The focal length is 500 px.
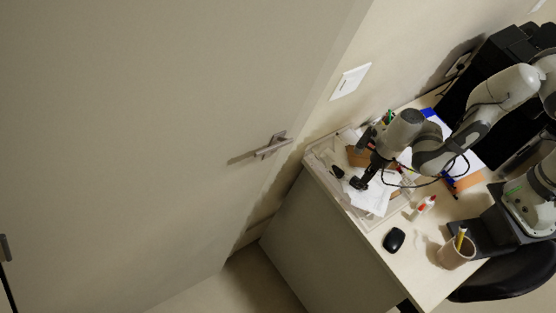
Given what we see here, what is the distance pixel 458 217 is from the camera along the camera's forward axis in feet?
6.36

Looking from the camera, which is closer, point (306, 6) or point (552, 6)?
point (306, 6)

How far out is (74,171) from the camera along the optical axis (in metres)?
1.02

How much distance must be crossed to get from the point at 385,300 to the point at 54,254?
1.16 m

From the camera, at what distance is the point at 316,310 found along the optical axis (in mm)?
2268

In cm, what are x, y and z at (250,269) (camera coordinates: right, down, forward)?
(-12.9, 53.1, 236.8)

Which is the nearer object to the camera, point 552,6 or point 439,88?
point 439,88

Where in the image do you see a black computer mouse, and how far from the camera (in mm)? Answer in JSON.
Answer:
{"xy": [391, 244], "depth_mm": 1741}

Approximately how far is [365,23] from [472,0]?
0.61 metres

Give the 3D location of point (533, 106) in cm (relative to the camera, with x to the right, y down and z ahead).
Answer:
(94.8, -18.5, 186.1)

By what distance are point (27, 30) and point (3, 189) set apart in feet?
1.23

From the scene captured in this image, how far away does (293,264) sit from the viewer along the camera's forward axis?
2.27 meters

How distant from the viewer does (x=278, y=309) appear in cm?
229.5

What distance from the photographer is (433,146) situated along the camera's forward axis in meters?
1.49

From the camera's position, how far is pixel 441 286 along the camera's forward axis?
1.74 m

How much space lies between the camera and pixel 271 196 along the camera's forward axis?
208.2cm

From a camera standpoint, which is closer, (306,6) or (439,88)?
(306,6)

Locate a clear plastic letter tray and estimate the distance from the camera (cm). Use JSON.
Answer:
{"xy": [395, 203], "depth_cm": 183.8}

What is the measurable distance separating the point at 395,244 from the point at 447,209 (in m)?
0.34

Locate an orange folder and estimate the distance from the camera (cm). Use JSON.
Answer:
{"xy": [460, 185], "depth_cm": 203.2}
